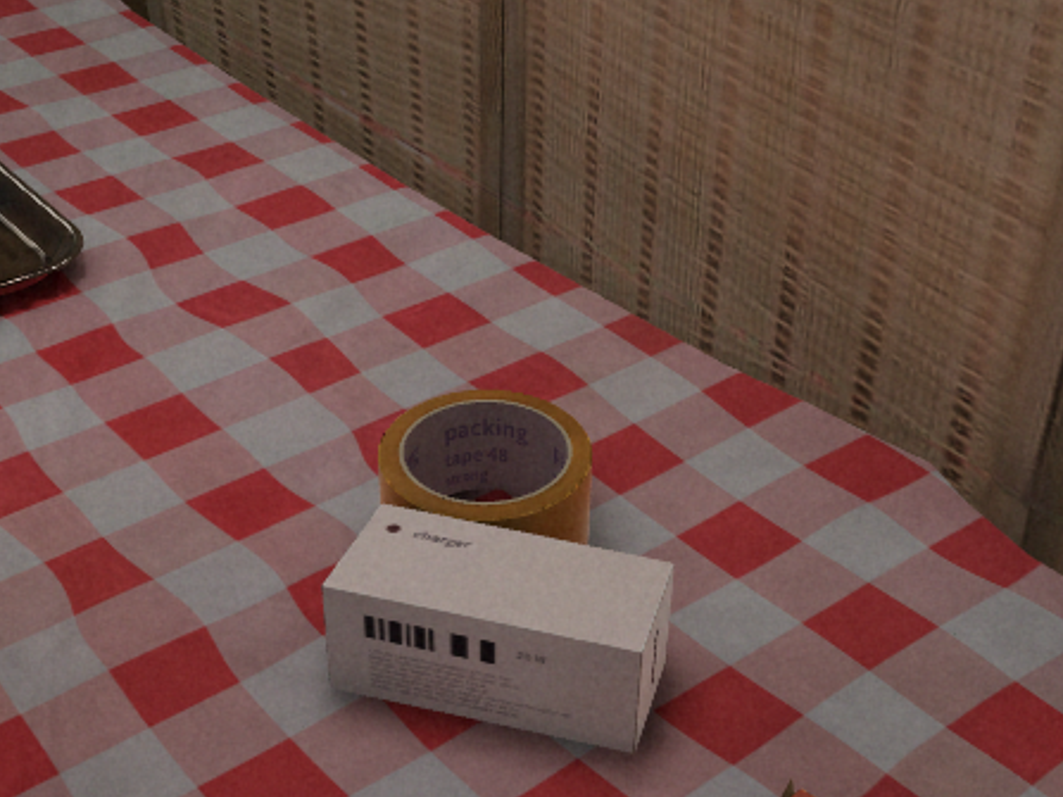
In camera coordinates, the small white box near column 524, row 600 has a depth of 66.9 cm.
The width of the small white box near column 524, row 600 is 8.4 cm.
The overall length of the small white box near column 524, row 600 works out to 15.2 cm.
